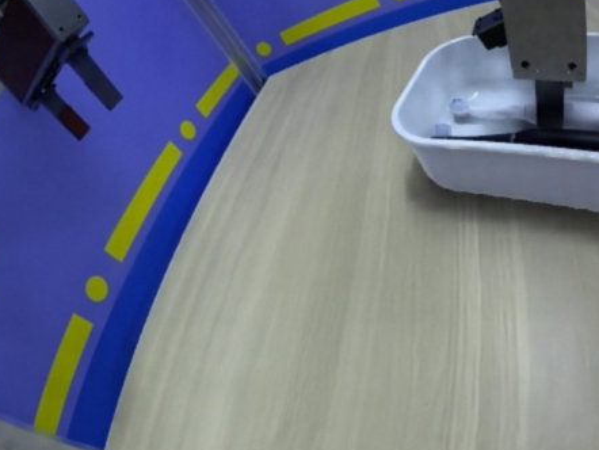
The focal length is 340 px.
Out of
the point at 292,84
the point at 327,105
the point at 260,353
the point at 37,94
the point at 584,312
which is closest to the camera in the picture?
the point at 584,312

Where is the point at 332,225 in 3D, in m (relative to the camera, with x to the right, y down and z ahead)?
(0.030, 0.001, 0.308)

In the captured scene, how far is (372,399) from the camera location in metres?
0.195

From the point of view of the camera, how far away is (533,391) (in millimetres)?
142

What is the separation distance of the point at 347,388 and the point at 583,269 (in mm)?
175

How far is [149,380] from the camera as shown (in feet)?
1.049

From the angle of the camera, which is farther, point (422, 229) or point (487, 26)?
point (422, 229)

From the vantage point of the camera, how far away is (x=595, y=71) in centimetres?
19.5

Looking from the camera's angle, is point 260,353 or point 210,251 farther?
point 210,251

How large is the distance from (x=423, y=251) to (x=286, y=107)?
0.368 meters

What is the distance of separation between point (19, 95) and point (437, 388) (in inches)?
19.74

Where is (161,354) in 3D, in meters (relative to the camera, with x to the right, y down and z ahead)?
(-0.151, 0.139, 0.333)

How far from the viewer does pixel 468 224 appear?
231mm

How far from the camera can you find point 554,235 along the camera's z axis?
0.184 meters

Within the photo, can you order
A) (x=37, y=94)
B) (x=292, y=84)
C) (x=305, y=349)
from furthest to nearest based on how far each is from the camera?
(x=292, y=84)
(x=37, y=94)
(x=305, y=349)

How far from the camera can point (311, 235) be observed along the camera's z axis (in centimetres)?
31.6

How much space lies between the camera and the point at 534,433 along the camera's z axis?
128mm

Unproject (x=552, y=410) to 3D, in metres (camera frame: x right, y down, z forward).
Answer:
(0.134, 0.102, 0.129)

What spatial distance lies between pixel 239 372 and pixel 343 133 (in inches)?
11.09

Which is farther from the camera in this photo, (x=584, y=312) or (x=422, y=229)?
(x=422, y=229)

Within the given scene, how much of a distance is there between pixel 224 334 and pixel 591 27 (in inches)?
22.02

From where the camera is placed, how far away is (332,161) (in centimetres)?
36.7

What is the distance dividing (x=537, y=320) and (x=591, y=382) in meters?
0.053
